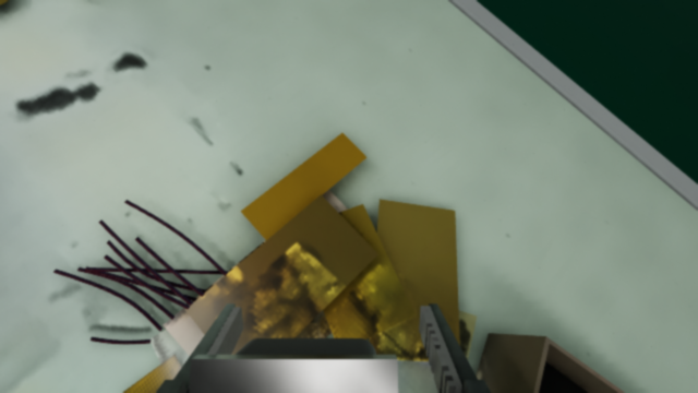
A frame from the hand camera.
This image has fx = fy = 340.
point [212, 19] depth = 10.6 in
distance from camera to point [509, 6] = 13.3 in
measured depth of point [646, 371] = 8.9 in
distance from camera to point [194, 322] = 7.5 in
